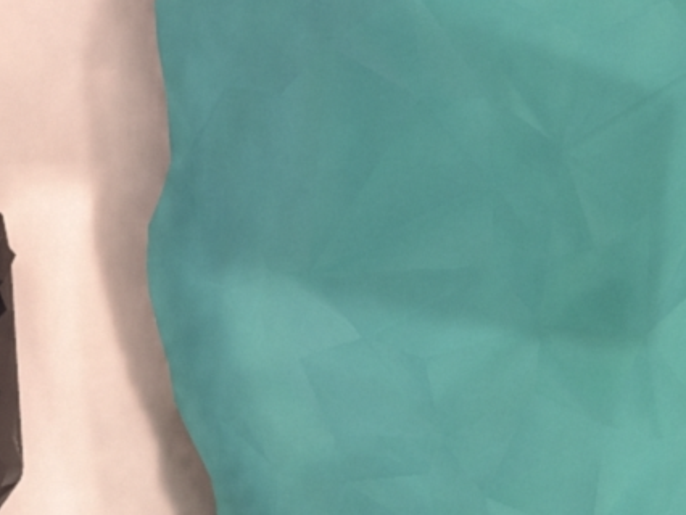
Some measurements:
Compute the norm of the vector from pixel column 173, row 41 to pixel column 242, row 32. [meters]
roughly 0.005 metres
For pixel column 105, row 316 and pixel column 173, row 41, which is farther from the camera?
pixel column 105, row 316
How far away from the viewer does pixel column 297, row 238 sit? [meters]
roughly 0.093 metres
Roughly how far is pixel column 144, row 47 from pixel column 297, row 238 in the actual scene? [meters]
roughly 0.022 metres
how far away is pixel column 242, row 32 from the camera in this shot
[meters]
roughly 0.086 metres
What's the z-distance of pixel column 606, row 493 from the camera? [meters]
roughly 0.113 metres
